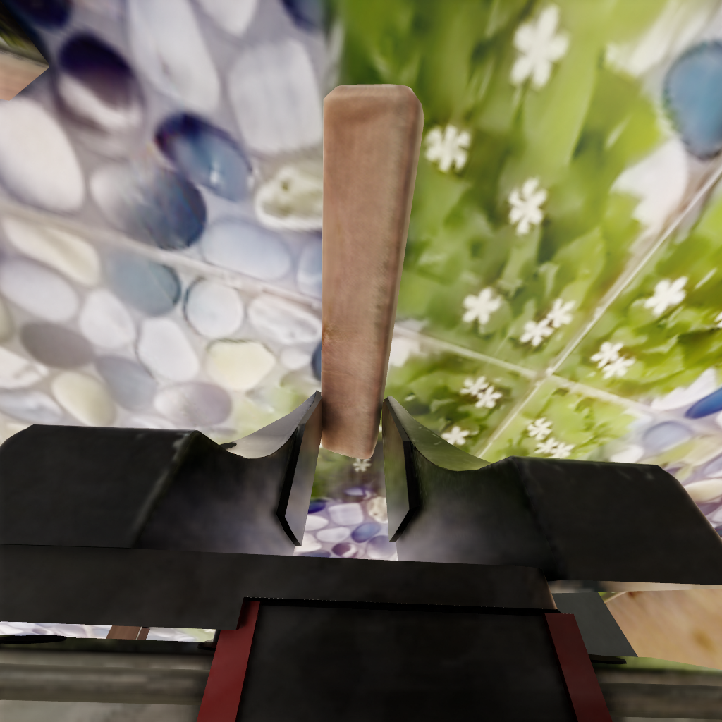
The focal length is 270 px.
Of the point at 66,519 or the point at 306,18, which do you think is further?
the point at 306,18

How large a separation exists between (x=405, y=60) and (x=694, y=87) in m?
0.134

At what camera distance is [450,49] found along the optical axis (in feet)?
0.382

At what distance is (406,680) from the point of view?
0.022 metres

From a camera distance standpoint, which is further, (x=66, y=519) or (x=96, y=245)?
(x=96, y=245)

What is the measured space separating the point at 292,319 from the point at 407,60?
137 millimetres

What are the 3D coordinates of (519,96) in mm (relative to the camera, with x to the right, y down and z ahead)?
(73, -122, 125)

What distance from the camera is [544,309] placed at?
0.586ft

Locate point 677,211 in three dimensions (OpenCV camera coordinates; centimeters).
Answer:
(17.6, -8.3, 15.0)

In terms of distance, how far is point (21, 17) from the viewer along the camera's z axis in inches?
4.30

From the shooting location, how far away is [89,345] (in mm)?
186

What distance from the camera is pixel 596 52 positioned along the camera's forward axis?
0.118 meters

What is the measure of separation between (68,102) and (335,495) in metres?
0.318

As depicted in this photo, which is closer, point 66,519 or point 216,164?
point 66,519

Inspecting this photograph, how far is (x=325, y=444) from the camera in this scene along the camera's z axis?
0.476 feet

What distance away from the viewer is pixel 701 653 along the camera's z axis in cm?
34.4

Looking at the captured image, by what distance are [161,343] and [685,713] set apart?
0.775 ft
